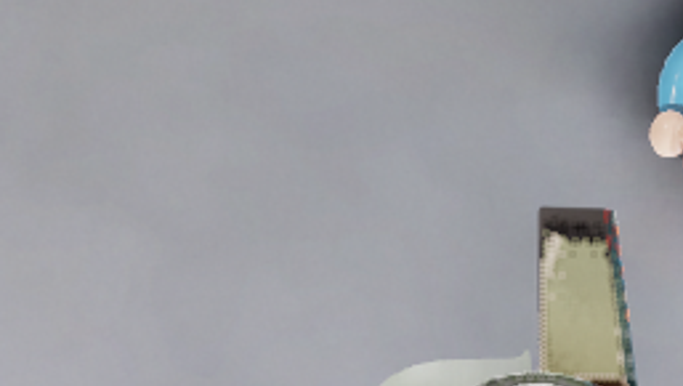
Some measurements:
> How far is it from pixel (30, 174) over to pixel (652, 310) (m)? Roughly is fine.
0.08 m
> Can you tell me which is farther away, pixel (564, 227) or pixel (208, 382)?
pixel (208, 382)
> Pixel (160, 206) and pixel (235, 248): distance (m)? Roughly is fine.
0.01 m
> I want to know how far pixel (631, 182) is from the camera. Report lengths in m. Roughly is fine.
0.22 m
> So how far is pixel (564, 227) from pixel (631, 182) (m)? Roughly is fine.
0.07 m
